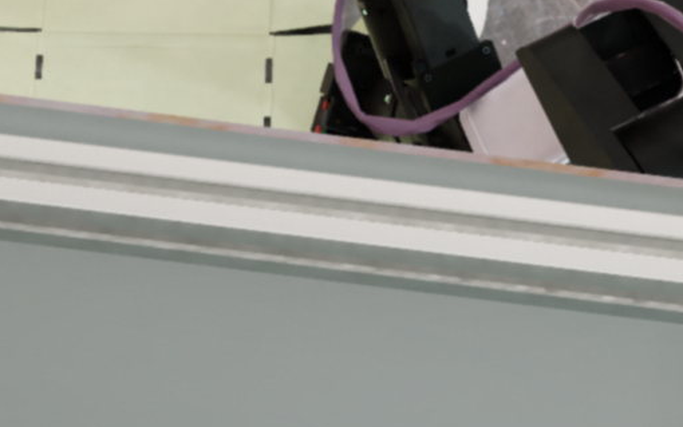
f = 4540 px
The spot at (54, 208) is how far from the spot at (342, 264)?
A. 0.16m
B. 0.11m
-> B.
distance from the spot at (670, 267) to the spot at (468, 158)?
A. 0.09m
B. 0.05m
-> A.
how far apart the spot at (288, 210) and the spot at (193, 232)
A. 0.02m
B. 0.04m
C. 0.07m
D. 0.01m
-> B.
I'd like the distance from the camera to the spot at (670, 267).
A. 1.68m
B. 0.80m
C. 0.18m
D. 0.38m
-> A.
